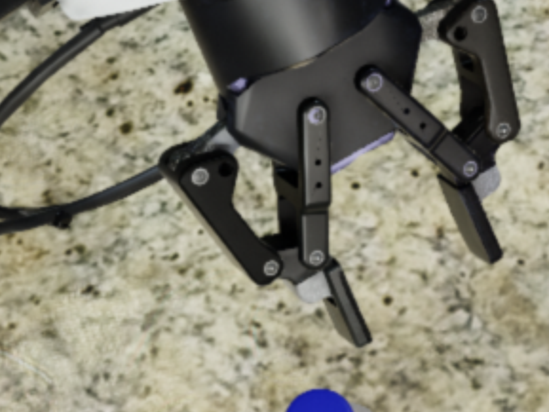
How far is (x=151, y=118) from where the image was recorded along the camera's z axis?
1098 millimetres

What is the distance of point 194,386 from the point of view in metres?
1.00

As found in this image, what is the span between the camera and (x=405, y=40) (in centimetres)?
72.8

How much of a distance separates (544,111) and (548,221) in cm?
7.3

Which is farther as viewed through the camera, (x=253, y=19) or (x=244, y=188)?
(x=244, y=188)

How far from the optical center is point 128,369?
3.317 ft

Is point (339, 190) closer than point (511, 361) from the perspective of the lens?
No

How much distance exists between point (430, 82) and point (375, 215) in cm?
9.4

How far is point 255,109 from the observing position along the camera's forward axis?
0.71 m

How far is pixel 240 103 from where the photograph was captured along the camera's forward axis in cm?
71.0

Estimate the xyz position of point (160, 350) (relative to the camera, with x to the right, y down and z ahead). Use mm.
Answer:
(-60, 76, 1016)

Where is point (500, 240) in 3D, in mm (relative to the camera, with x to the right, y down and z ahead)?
(121, 18, 1036)

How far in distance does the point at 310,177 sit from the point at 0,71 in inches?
17.45

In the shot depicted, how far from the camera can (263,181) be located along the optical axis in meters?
1.07

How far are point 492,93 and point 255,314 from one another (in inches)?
12.27

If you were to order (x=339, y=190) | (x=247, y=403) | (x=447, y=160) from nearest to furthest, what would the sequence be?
1. (x=447, y=160)
2. (x=247, y=403)
3. (x=339, y=190)

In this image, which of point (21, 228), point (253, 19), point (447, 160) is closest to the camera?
point (253, 19)

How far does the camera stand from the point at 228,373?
100.5 centimetres

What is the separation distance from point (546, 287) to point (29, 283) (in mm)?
276

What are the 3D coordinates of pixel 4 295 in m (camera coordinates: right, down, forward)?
(-0.145, 0.048, 1.042)

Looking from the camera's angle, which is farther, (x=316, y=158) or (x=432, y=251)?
(x=432, y=251)

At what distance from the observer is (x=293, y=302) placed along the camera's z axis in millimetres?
1025

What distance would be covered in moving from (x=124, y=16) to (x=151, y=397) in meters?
0.35
